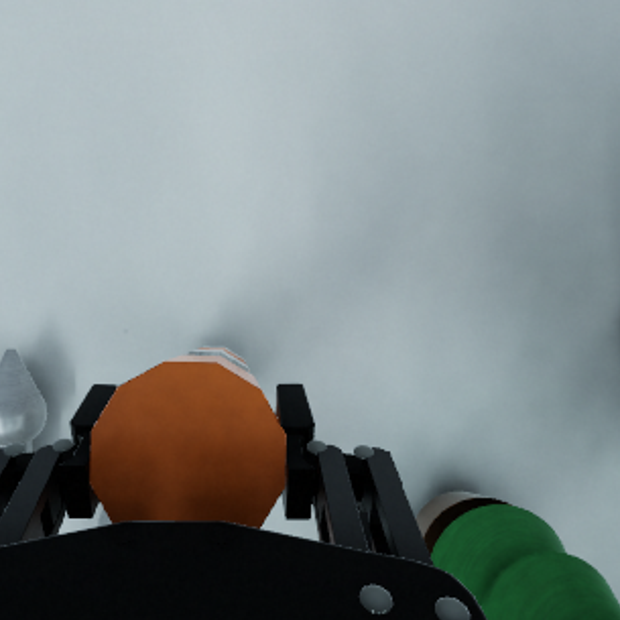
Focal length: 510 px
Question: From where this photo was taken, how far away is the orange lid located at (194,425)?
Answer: I'd estimate 0.106 m.

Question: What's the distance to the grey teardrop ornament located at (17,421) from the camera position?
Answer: About 0.227 m from the camera.

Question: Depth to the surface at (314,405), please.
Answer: Maybe 0.282 m.

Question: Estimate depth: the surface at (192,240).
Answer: The depth is 0.277 m.

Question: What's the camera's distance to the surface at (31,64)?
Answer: That's 0.269 m.

